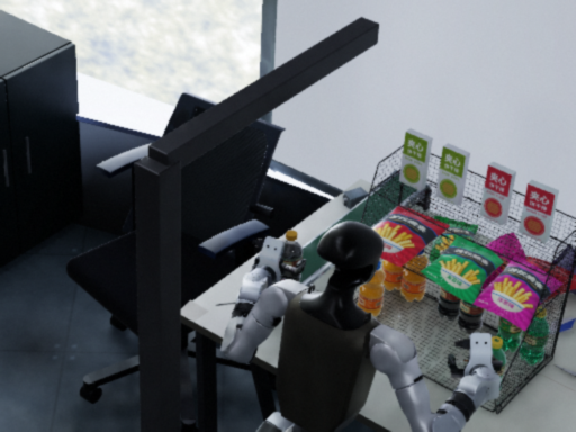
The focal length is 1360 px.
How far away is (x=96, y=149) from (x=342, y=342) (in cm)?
215.8

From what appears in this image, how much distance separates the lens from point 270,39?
4226 mm

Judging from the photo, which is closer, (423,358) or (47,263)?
(423,358)

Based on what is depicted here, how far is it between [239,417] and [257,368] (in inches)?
20.98

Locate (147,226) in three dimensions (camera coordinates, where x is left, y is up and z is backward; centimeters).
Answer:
(21.0, -1.6, -204.5)

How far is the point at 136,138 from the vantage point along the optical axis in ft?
15.32

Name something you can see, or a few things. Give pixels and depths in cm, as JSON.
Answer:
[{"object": "red white box", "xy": [537, 223], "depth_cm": 312.8}, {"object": "green chip bag", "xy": [468, 269], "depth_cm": 320.4}]

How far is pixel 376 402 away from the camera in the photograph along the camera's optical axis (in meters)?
3.19

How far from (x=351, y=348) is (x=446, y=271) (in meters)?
0.48

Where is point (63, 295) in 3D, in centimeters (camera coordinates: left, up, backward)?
(76.6, -27.1, -465.8)

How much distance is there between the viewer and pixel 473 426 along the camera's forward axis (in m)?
3.13

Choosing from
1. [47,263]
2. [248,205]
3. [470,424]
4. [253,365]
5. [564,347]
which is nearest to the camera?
[470,424]

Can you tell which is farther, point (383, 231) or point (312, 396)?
point (383, 231)

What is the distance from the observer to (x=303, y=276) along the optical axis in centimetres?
344.2

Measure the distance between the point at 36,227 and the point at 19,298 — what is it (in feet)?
0.90

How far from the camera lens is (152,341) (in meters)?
2.17

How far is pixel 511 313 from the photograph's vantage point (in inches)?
122.71

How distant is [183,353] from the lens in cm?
426.8
